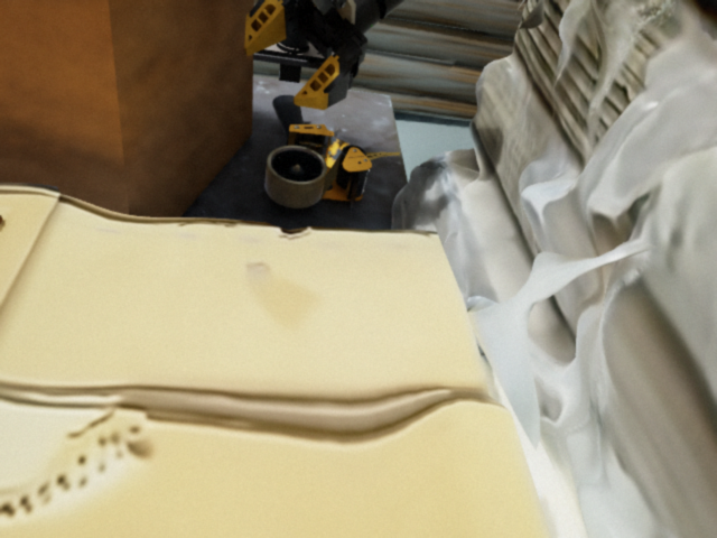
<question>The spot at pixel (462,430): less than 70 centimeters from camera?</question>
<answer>yep</answer>
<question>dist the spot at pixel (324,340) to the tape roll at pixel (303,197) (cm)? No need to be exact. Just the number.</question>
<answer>37</answer>
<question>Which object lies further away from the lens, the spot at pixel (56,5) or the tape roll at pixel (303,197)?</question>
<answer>tape roll at pixel (303,197)</answer>
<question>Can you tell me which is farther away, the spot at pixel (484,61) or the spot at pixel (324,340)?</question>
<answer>spot at pixel (484,61)</answer>
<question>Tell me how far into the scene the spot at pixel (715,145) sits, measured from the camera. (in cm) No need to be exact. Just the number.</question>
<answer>34</answer>
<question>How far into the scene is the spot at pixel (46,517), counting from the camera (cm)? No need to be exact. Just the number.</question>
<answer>30</answer>
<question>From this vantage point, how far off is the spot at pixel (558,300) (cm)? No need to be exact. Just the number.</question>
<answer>54</answer>
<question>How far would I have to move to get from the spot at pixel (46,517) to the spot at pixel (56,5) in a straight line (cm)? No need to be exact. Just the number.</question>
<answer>38</answer>
